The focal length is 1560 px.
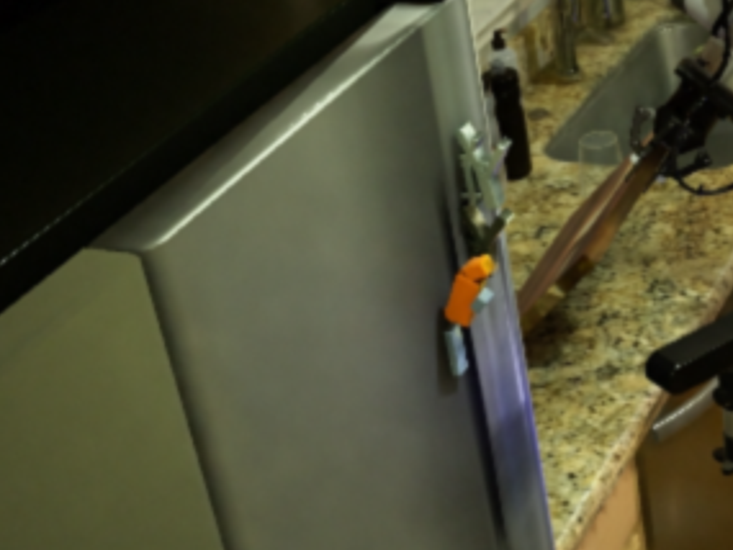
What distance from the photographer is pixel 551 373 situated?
224.0 cm

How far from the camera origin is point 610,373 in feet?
7.25

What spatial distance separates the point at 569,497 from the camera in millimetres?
1986

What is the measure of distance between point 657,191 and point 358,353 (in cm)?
160.3

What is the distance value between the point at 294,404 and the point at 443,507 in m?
0.27

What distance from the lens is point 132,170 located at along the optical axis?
1.01 meters

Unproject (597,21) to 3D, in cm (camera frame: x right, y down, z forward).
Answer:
(50.1, -54.9, 335.8)

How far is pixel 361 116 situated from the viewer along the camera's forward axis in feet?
3.71

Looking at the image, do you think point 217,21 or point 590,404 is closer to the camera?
point 217,21

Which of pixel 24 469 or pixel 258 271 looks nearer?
pixel 24 469

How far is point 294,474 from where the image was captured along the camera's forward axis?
1100 mm

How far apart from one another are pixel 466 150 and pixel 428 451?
9.73 inches

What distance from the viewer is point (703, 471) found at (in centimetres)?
244.5

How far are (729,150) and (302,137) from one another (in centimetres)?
237.9

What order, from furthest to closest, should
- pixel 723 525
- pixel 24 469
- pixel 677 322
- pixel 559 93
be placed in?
pixel 559 93 > pixel 723 525 > pixel 677 322 > pixel 24 469

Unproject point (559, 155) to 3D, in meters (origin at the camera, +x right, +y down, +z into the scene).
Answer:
(0.372, -0.231, 2.994)

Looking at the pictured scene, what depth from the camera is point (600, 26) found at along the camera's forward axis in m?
3.36
